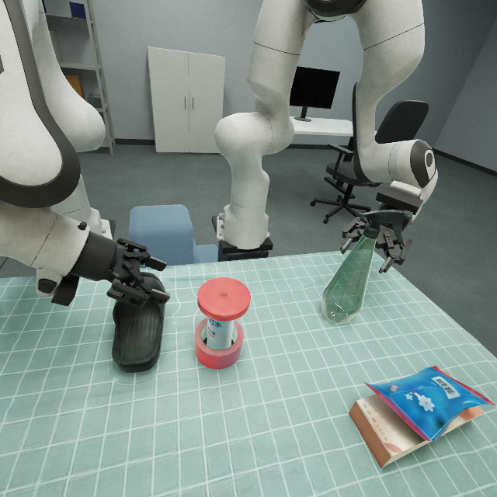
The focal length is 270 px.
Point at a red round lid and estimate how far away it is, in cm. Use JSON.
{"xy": [236, 300], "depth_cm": 48.7}
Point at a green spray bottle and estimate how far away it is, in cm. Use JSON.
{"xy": [358, 265], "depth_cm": 58.5}
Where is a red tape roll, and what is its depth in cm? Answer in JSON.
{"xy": [201, 350], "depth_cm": 52.8}
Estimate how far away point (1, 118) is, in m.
0.283
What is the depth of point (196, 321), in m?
0.639
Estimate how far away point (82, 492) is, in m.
0.379
